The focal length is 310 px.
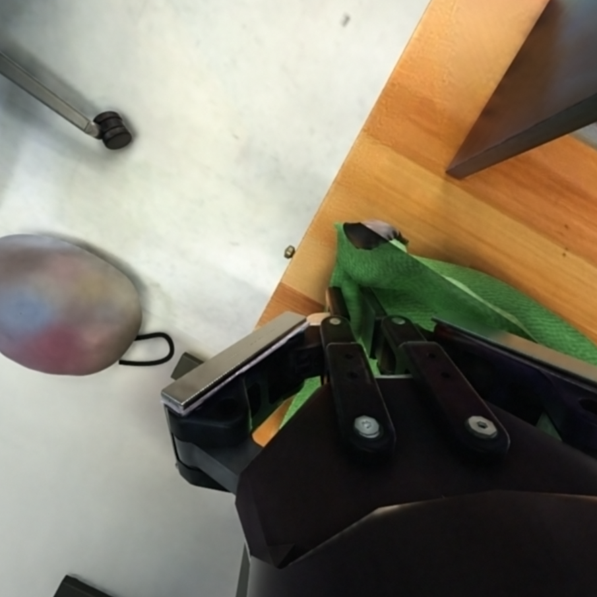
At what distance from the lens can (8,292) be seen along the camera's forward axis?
0.597 meters

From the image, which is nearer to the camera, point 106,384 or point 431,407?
point 431,407

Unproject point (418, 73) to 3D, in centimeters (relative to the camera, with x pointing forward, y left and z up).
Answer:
(16.0, -6.0, 11.4)

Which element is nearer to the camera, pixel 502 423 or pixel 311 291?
pixel 502 423

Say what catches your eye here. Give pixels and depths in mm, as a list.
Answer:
- office chair (113, 133): 631 mm
- bag (73, 334): 624 mm

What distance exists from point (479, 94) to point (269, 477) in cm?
19.7

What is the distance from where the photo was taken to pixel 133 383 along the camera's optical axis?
80.0cm

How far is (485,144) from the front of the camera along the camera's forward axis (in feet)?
0.457

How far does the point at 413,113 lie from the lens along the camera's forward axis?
0.164 metres

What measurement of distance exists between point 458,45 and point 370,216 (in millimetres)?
91

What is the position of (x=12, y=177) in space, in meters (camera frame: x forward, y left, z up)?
(0.701, 0.673, 0.284)

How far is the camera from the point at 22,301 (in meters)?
0.604

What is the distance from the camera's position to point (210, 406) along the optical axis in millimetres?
82

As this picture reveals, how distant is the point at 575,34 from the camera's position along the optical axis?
0.115 m

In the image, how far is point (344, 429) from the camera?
0.236 feet

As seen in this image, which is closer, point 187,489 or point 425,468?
point 425,468

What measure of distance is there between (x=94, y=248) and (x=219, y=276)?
1.022 ft

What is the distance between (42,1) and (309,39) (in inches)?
22.66
